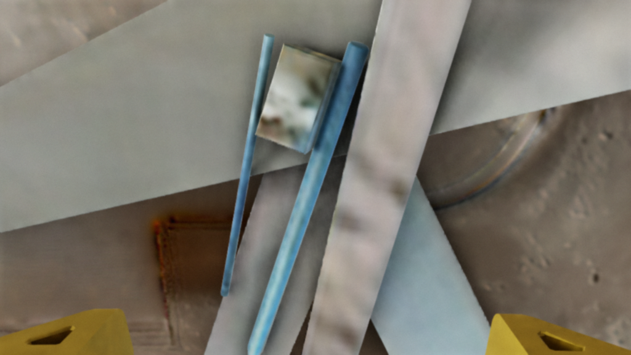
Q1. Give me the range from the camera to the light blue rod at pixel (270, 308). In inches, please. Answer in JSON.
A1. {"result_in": 9.4}

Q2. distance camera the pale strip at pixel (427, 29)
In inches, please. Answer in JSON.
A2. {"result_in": 6.9}

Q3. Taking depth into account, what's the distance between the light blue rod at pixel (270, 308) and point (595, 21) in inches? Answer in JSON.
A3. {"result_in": 6.4}

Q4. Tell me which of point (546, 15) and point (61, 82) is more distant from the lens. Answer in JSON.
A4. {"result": "point (61, 82)"}

